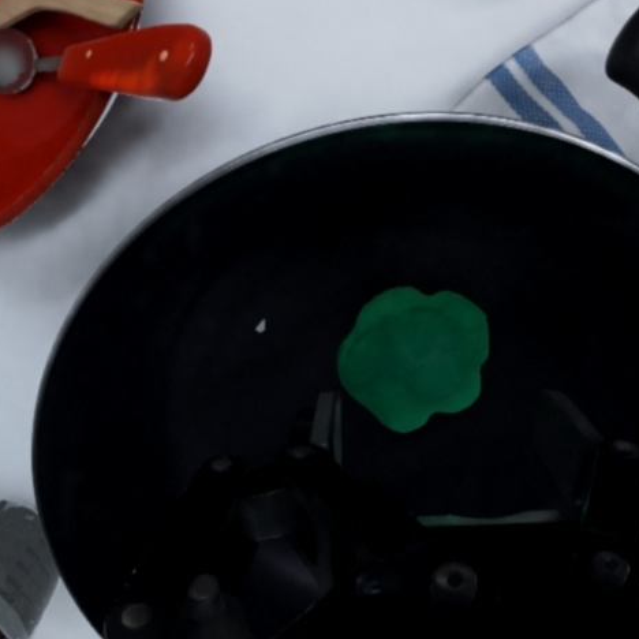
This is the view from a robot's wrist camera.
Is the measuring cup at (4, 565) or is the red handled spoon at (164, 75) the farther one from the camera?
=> measuring cup
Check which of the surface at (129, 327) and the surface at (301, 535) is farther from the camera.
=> surface at (129, 327)
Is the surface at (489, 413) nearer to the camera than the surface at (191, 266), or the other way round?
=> surface at (191, 266)
